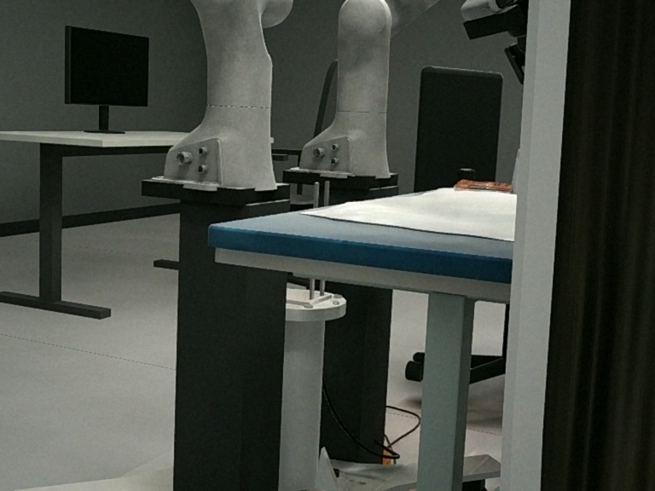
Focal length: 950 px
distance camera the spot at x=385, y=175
Approx. 2.07 meters.

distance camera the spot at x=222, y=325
Approx. 1.63 meters.

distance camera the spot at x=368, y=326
Approx. 2.08 meters.

